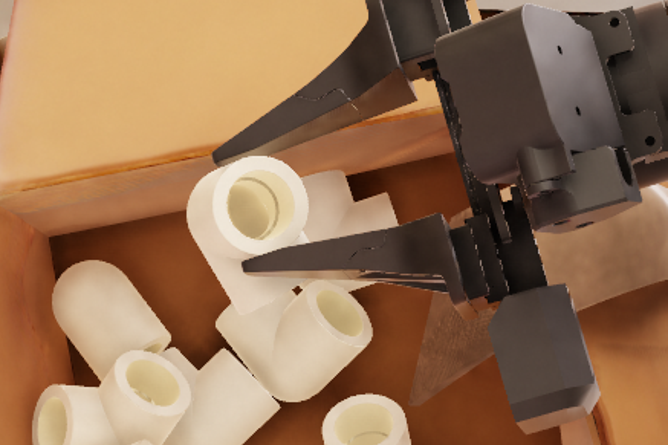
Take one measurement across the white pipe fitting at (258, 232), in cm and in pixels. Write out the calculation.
Physical span ≈ 5.0 cm
Opposite edges: (225, 165), (288, 292)
Span in pixels = √((288 - 225)² + (292 - 165)²) = 142 px
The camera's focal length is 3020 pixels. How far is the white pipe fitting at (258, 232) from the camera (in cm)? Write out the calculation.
Depth = focal length × physical span / span in pixels = 3020 × 5.0 / 142 = 106.3 cm
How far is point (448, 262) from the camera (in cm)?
96.1
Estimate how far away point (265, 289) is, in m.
1.01
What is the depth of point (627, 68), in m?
0.96
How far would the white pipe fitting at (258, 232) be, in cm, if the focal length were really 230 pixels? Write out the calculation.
Depth = focal length × physical span / span in pixels = 230 × 5.0 / 142 = 8.1 cm
